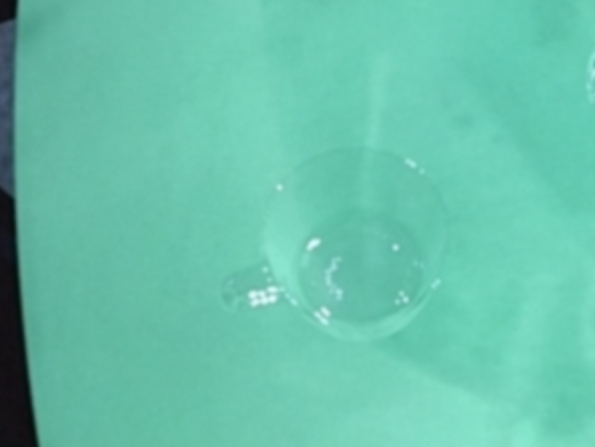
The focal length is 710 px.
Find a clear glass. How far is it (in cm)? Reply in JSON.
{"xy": [335, 243], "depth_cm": 40.1}
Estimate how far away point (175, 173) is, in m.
0.423
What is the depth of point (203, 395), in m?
0.375
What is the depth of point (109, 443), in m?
0.362
